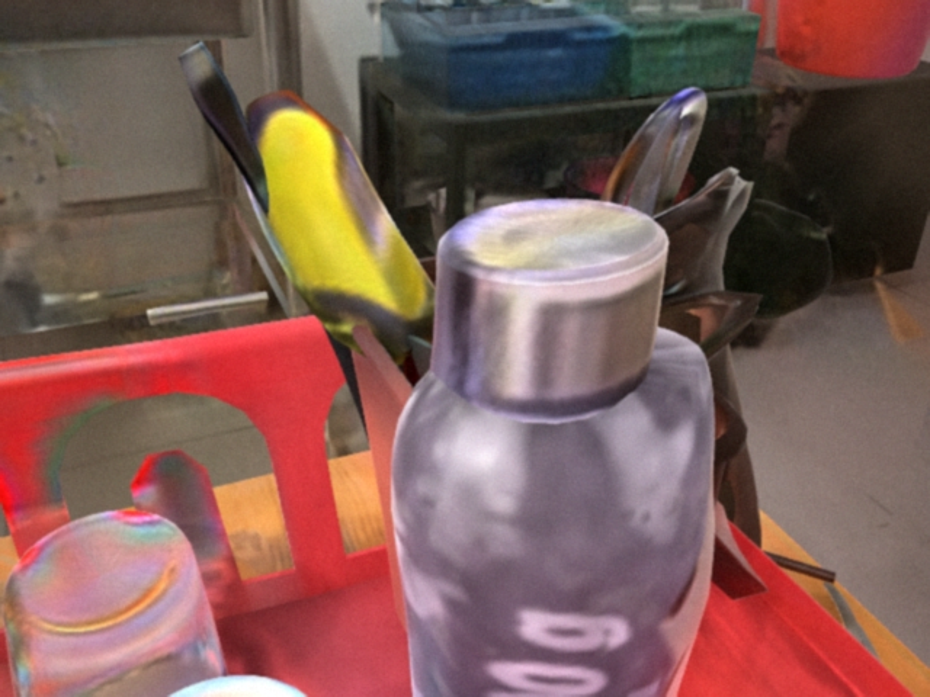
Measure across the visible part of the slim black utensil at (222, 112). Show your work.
Physical size: about 5.2 cm
Endpoints: (190, 48), (268, 205)
Size in pixels = sqrt((268 - 190)^2 + (205 - 48)^2) = 175 px
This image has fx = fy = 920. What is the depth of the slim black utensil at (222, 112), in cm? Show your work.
Distance = focal length * physical size / size in pixels = 920 * 5.2 / 175 = 27.3 cm
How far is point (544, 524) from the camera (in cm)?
16.8
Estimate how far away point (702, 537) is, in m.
0.187
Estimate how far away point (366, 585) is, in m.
0.395
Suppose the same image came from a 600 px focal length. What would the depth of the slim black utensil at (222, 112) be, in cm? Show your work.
Distance = focal length * physical size / size in pixels = 600 * 5.2 / 175 = 17.8 cm
